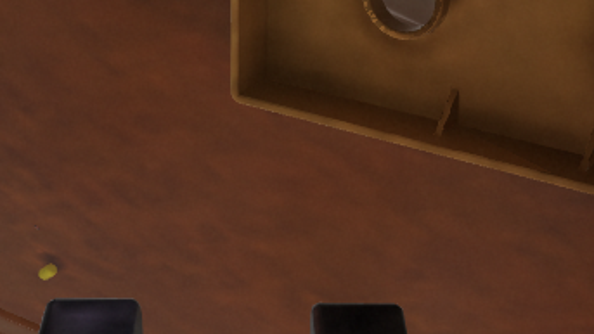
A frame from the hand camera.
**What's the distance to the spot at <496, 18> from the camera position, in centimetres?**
16.9cm

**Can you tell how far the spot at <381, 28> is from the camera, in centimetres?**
17.6cm

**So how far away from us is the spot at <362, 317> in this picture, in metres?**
0.094m

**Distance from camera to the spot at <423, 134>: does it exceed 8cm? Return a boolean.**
True

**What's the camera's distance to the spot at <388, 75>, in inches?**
7.1in

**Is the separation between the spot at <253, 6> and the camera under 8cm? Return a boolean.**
False

